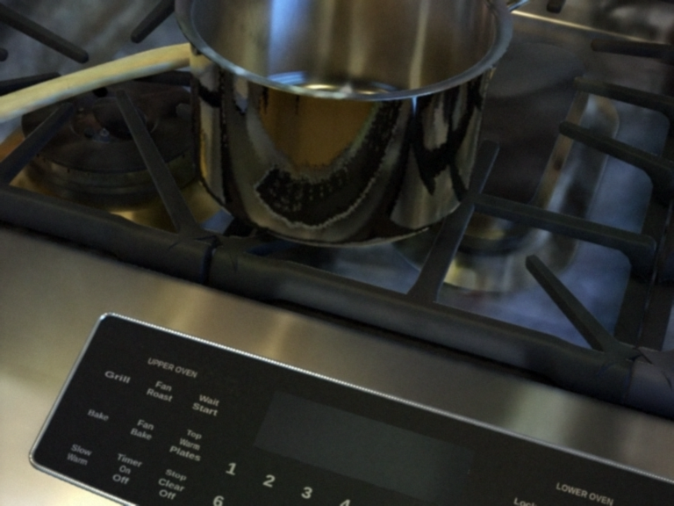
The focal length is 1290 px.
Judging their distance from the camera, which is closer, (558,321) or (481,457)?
(481,457)

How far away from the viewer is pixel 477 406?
24.18 inches

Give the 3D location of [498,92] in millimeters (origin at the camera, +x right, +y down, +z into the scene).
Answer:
(108, -108, 869)

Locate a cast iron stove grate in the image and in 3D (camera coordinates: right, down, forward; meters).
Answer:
(581, 373), at (0.117, 0.058, 0.617)

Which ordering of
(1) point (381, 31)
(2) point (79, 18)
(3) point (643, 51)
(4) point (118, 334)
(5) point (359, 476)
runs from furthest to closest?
(2) point (79, 18) → (3) point (643, 51) → (1) point (381, 31) → (4) point (118, 334) → (5) point (359, 476)

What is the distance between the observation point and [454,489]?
0.59 meters

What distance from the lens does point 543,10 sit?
1.03m

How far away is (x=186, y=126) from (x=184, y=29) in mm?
189

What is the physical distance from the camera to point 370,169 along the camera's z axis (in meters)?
0.62

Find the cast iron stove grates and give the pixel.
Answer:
(93, 228)

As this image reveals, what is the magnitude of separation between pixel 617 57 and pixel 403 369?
46.0cm

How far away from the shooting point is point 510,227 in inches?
30.68

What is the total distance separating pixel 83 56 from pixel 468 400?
0.35 meters

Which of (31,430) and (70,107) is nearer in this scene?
(31,430)

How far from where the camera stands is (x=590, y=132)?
76.7cm

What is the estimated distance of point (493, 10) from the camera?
2.186 ft

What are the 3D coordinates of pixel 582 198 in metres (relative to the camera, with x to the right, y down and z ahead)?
(0.160, -0.036, 0.841)

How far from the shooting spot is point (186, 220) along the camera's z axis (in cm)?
67.9

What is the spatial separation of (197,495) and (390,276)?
22.3 cm
